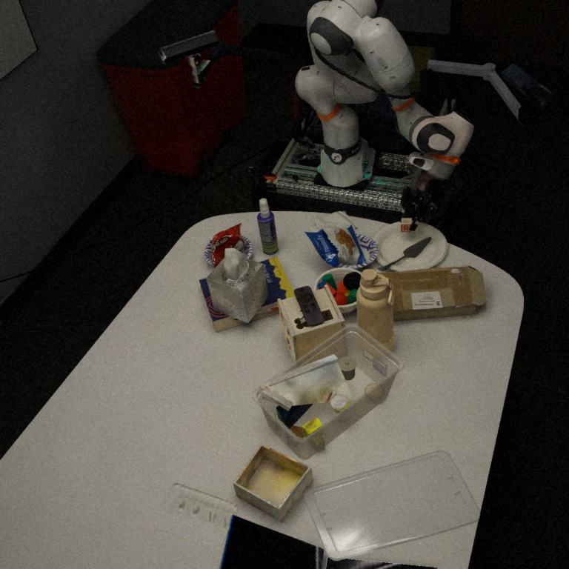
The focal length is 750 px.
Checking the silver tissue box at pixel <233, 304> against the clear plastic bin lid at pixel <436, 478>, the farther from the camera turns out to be the silver tissue box.
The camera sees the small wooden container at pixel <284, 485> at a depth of 1.73 m.
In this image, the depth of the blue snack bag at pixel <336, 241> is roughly 2.19 m.
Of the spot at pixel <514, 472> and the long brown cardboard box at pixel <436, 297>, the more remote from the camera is the spot at pixel <514, 472>.
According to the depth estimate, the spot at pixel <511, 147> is 3.83 m from the camera.
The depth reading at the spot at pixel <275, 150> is 2.63 m.
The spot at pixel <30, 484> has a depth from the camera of 1.81 m.
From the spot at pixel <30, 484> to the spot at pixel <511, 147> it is 2.94 m.
